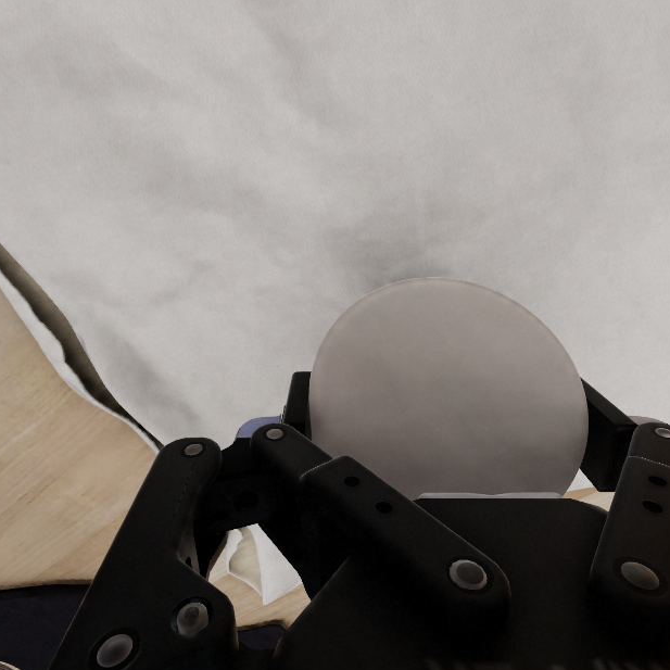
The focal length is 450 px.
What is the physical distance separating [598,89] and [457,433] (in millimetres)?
159

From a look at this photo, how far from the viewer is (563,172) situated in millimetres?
202

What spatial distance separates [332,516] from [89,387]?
0.225 metres

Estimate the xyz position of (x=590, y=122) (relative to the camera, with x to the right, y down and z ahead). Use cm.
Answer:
(10.8, -9.0, 19.2)

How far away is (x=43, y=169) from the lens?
7.61 inches

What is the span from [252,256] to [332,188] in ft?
0.172

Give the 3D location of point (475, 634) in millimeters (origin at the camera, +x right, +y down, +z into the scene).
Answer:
(20, 42, 63)

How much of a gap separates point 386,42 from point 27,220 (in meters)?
0.171

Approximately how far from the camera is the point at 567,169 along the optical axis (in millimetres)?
201

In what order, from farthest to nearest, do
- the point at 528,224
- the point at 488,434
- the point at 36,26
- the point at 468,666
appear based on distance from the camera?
the point at 528,224, the point at 36,26, the point at 488,434, the point at 468,666

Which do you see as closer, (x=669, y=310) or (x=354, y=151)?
(x=354, y=151)

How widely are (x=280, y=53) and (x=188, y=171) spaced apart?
61 mm

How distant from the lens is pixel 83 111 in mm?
184

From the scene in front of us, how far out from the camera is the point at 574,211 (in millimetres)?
212

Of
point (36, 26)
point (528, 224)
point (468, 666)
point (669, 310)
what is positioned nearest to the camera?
point (468, 666)

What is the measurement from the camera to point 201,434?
27.7cm

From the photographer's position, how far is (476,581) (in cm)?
6.6

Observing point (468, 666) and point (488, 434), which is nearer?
point (468, 666)

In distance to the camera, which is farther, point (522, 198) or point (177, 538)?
point (522, 198)

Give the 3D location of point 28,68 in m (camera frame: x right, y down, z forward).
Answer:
(-0.116, -0.101, 0.174)

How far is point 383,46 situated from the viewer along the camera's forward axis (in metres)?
0.179

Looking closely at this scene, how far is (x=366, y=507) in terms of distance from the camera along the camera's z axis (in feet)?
0.265

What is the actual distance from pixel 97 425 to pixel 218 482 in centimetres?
22.6
